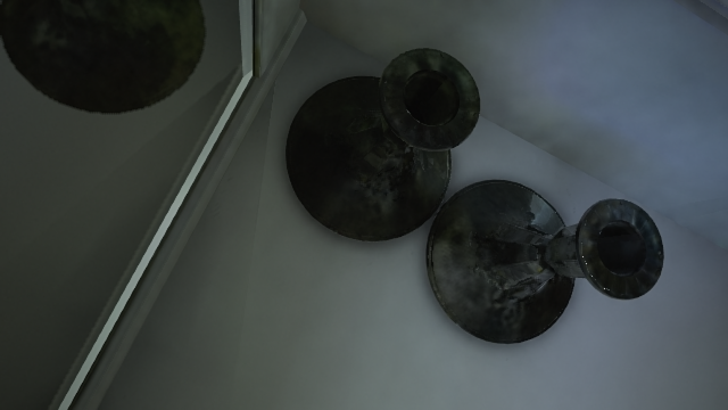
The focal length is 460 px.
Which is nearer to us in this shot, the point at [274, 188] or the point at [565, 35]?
point at [565, 35]
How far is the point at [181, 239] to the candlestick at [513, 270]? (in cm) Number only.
16.4
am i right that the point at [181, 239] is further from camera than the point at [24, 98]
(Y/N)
Y
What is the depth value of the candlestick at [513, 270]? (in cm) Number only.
22.9
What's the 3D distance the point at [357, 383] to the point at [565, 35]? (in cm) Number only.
18.8
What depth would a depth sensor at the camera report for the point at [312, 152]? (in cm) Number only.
23.5
